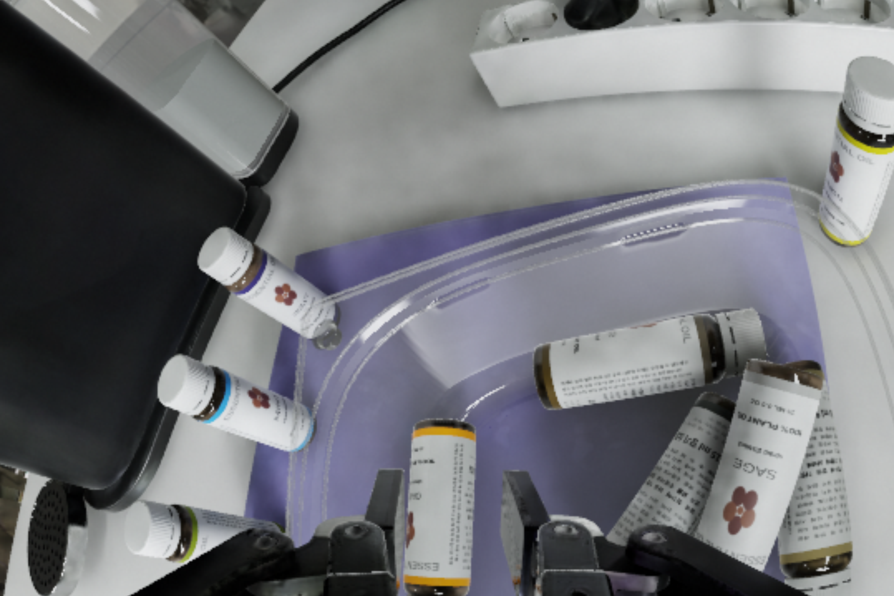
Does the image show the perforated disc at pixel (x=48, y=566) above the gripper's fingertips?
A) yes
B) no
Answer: B) no
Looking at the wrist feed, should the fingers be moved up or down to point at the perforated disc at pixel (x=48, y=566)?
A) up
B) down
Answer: B) down
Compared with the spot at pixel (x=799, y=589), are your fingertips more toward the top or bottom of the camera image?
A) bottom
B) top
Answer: B) top
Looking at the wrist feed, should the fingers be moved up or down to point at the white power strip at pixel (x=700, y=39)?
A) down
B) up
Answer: B) up
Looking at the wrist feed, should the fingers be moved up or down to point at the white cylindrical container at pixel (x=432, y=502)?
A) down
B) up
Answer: A) down
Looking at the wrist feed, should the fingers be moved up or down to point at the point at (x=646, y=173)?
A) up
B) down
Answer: A) up
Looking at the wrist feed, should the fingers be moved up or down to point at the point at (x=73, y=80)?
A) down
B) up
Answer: B) up
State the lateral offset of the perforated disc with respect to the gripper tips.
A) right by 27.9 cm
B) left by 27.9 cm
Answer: B) left by 27.9 cm
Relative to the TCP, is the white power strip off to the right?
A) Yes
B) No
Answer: A) Yes
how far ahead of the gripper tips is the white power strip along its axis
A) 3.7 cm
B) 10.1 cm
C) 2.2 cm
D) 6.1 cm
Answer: D) 6.1 cm
